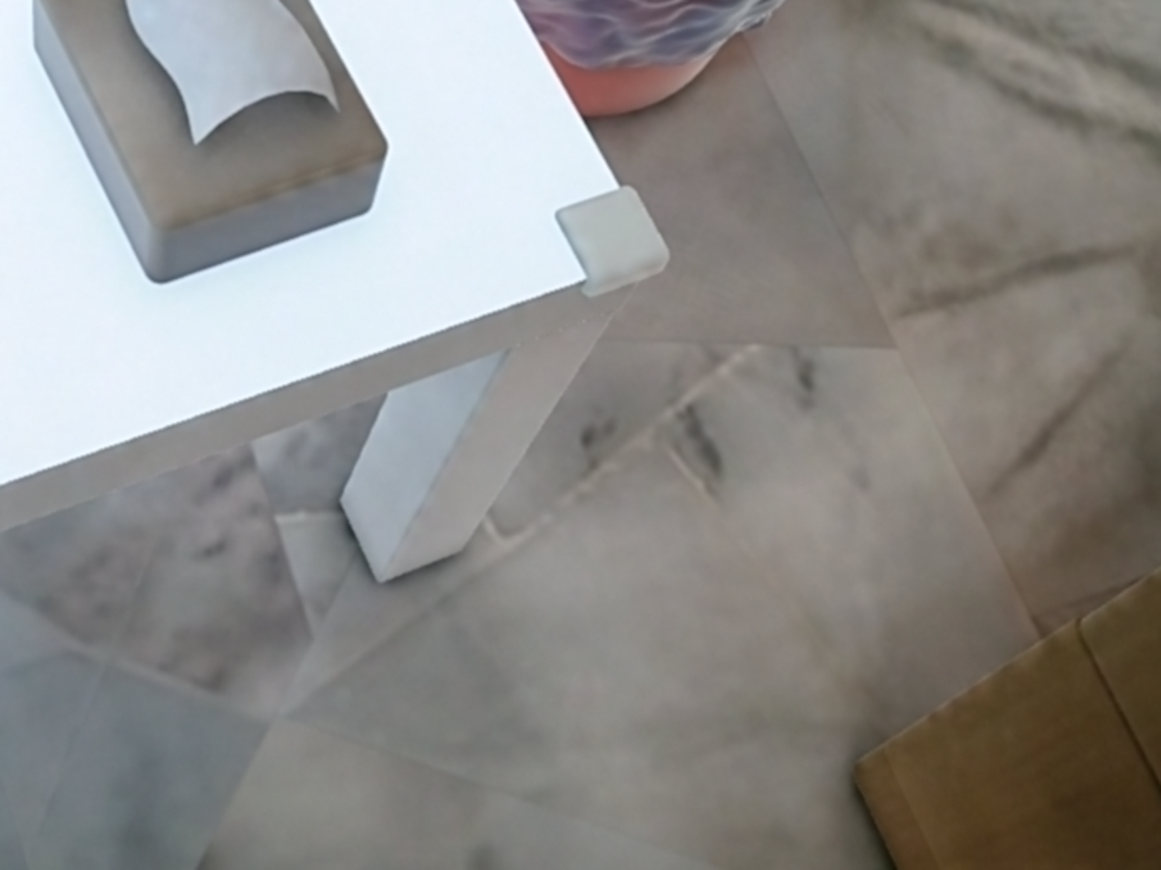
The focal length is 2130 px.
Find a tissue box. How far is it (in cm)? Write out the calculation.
Location: (232, 47)
Opposite edges: (84, 149), (327, 30)
Size in the image = √((327 - 84)² + (149 - 30)²) = 271 px
True size ≈ 9.4 cm
Distance from the camera = focal length × true size / size in the image = 2130 × 9.4 / 271 = 73.9 cm
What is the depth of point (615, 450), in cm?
111.5
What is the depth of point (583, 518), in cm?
109.5
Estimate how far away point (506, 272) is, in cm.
76.4
